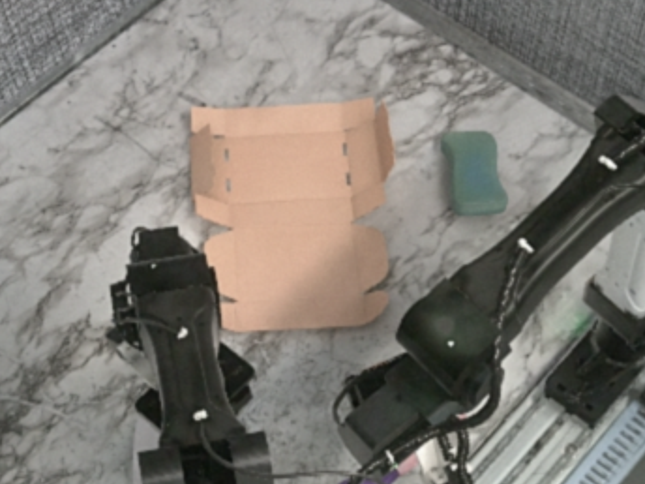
[request] Estimate how far point (585, 169) lies from the unfolded cardboard box at (274, 197) in the physical scene. Round it.
[reply] 0.6 m
[request] Estimate how far point (570, 252) lies from point (445, 38) in the physical scene. Round it.
[reply] 0.8 m
[request] Estimate how far point (36, 477) lies from point (600, 122) in the physical scene. Round it.
[reply] 0.7 m
[request] Estimate how far point (338, 104) lies from point (293, 51) in the physical scene. Round it.
[reply] 0.1 m
[request] Which is more close to camera, point (585, 169) or the unfolded cardboard box at (274, 197)?
[reply] Point (585, 169)
[request] Find the depth of point (570, 252). Round it.
[reply] 1.1 m
[request] Which has more distance from the camera: point (445, 38) or point (36, 477)?
[reply] Point (445, 38)
